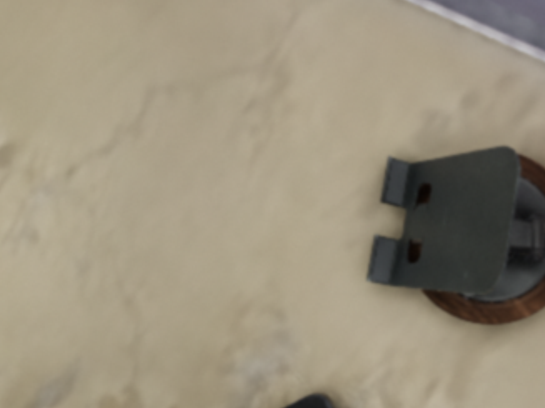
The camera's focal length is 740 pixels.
The distance from the dark grey phone stand @ 494,227 to the point at 75,375 is 25.3 cm.
Measured from the camera, the point at 75,375 sits behind the dark grey phone stand @ 494,227 by 12.4 cm.
Seen from the camera, the point at 509,362 lies at a depth of 37.7 cm.
The distance between the lens and the point at 169,393 is 42.1 cm.
The distance between the lens and the point at 279,208 is 42.0 cm.
The image puts the point at 187,154 at a depth of 43.7 cm.
The camera sees the point at 15,124 at a depth of 46.6 cm.
Looking through the camera, the point at 5,293 is about 45.2 cm away.
